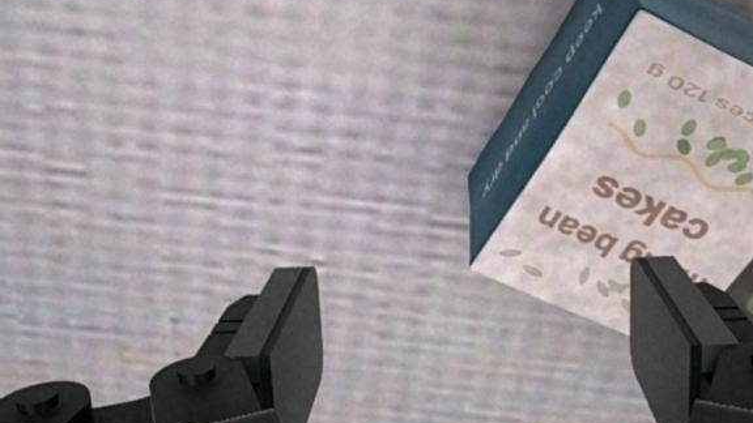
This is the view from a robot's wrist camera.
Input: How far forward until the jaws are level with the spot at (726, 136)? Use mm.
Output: I'd say 84 millimeters.
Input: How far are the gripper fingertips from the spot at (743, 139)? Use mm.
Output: About 113 millimeters.
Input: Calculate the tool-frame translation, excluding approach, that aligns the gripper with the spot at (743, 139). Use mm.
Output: The in-plane displacement from the gripper axis to the spot at (743, 139) amounts to 74 millimeters right and 14 millimeters up.
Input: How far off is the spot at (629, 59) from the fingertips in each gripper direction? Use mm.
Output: Head 41 millimeters right, 37 millimeters up and 77 millimeters forward.
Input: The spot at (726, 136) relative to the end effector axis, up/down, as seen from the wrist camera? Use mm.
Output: 15 millimeters up.
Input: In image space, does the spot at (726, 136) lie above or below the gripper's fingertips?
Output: In the 2D image, the spot at (726, 136) is above the gripper's fingertips.
